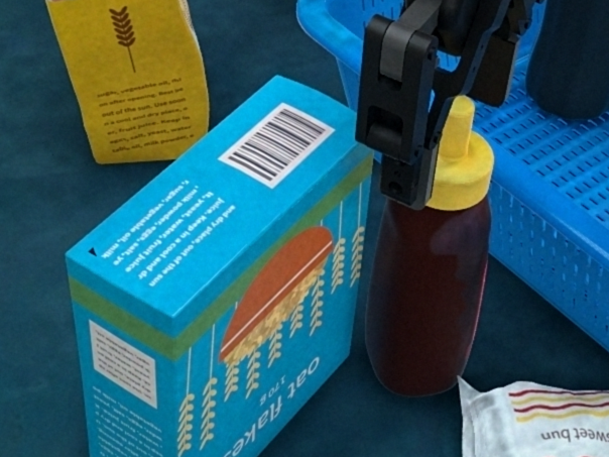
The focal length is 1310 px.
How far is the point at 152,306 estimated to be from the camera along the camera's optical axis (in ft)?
1.626

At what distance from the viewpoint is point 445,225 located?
23.02 inches

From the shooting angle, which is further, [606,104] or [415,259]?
[606,104]

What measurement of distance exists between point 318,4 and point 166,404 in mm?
280

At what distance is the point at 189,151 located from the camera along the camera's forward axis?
55.5 centimetres

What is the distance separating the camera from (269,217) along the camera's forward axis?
530 mm

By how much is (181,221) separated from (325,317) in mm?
128

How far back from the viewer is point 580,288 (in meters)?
0.669

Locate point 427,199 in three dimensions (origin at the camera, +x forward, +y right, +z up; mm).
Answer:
(547, 51, 12)

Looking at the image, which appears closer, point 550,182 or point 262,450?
point 262,450

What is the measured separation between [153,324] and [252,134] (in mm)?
103

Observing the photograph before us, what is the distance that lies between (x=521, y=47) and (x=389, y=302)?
12.00 inches

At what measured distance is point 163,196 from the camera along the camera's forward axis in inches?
21.05

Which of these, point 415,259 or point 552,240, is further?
point 552,240

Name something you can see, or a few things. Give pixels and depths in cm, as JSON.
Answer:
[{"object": "white snack bag", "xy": [522, 436], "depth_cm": 61.9}, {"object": "light blue cereal box", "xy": [218, 302], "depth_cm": 51.9}, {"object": "dark syrup bottle", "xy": [407, 290], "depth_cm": 60.8}]

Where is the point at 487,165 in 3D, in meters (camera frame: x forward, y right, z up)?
(0.576, 0.081, 0.028)

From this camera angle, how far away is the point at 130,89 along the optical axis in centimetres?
74.3

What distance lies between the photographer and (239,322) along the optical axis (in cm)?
54.6
